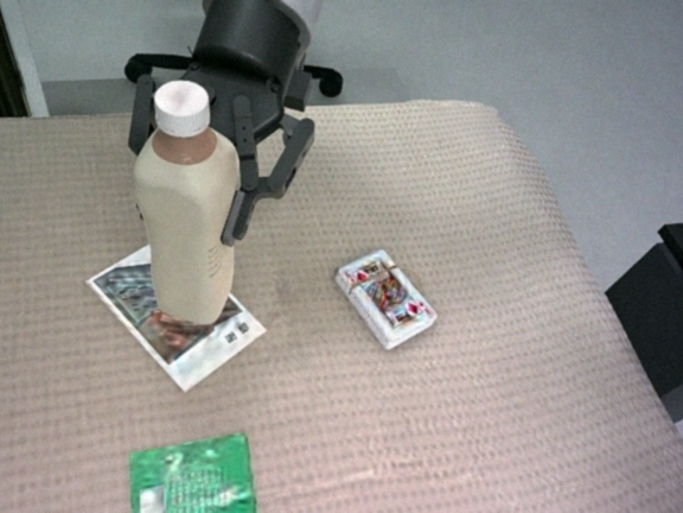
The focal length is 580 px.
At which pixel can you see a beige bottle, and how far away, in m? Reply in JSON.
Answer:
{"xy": [184, 195], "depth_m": 0.346}

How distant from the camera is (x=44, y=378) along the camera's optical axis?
1.475ft

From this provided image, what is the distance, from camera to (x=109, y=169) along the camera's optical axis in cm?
58.5

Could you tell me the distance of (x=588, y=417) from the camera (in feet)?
1.739

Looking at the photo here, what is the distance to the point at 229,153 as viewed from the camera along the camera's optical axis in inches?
14.36

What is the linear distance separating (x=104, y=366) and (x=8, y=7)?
80.0 cm

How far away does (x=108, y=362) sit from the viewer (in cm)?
46.8

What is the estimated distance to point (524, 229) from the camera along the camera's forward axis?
25.60 inches

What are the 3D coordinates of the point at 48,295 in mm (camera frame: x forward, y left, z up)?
(491, 256, -33)

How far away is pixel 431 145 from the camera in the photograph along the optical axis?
702 mm

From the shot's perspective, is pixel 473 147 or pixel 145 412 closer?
pixel 145 412

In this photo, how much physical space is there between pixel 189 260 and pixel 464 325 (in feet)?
0.917

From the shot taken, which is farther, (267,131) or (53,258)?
(53,258)

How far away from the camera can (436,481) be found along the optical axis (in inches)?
18.42

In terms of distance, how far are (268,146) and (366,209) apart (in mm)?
134

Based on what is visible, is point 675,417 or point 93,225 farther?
point 675,417

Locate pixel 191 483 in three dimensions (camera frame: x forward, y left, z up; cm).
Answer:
(42.2, 11.1, -16.7)

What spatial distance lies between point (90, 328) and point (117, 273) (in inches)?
2.26
